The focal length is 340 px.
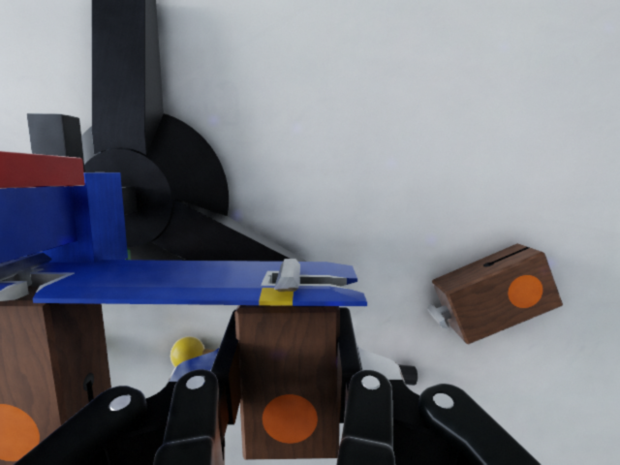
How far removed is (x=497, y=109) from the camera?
0.234 meters

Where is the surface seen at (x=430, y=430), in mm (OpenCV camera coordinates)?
(31, 51, 88)

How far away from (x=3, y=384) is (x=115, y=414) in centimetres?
7.6

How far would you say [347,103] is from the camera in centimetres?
23.3

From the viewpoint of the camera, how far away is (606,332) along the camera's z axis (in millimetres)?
261

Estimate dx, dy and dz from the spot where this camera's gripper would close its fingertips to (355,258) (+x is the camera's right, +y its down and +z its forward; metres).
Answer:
(0.041, -0.020, 0.108)

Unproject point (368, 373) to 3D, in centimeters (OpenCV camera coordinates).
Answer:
(1.7, 4.1, 9.9)

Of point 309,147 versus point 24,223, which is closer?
point 24,223

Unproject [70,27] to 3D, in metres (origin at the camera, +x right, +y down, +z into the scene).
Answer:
(-0.158, -0.135, 0.226)

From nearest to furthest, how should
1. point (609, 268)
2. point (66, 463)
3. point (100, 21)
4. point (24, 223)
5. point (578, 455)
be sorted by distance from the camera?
point (66, 463) < point (24, 223) < point (100, 21) < point (609, 268) < point (578, 455)

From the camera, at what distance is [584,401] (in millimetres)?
271

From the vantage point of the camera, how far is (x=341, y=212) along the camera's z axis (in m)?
0.246

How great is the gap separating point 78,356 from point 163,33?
7.93 inches

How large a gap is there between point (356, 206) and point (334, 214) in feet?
0.053

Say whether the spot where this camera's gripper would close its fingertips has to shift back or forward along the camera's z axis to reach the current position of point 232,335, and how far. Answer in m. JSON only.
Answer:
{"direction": "back", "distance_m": 0.022}

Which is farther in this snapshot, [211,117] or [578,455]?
[578,455]

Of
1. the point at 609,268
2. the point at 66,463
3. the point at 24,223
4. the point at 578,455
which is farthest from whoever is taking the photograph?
the point at 578,455

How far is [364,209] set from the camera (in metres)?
0.245

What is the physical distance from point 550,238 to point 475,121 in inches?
4.02

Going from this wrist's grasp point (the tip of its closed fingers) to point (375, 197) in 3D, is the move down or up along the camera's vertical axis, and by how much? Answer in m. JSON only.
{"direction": "up", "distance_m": 0.064}

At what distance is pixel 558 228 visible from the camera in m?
0.247

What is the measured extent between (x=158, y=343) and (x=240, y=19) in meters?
0.239

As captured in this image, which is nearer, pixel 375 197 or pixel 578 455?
pixel 375 197

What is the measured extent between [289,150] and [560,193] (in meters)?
0.194

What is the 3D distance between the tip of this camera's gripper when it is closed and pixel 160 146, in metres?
0.144

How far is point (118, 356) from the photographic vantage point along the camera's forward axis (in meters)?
0.265

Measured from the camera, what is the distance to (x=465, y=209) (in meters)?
0.245
